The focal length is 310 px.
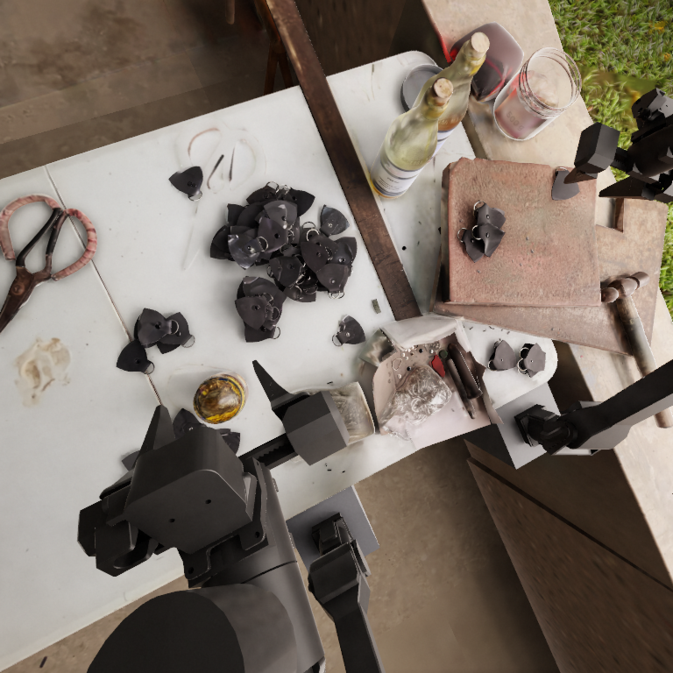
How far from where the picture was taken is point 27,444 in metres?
0.517

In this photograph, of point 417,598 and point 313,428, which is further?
point 417,598

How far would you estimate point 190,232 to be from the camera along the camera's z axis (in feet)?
1.821

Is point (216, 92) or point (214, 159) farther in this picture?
point (216, 92)

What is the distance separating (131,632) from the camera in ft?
0.350

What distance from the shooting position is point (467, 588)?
1420 mm

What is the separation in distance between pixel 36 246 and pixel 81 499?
0.429 meters

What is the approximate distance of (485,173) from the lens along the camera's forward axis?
573mm

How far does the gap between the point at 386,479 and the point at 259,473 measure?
1.307m

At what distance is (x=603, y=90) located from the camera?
5.685 feet

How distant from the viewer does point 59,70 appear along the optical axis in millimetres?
1182

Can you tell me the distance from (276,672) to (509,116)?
2.637ft

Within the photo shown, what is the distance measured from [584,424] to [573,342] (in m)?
0.197

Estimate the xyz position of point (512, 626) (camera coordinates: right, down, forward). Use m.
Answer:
(0.818, 1.353, 1.457)

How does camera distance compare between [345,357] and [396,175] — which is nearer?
[396,175]

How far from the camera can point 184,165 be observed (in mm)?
554

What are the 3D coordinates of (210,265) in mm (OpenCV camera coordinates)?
(-225, -128, 560)
